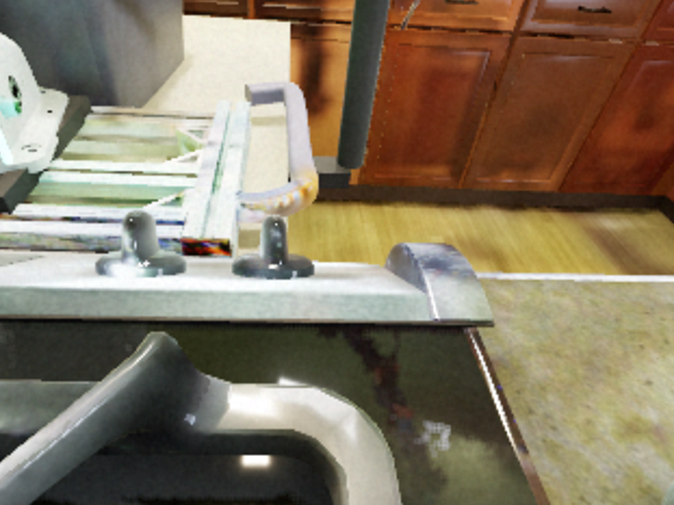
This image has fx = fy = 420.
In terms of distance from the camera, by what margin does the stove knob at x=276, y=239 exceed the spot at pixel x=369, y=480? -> 114 millimeters
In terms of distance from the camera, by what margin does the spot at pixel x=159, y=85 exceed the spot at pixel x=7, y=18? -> 188 millimeters
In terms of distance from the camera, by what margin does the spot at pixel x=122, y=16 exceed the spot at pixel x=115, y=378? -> 433 millimeters
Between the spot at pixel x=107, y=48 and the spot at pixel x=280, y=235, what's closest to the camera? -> the spot at pixel x=280, y=235
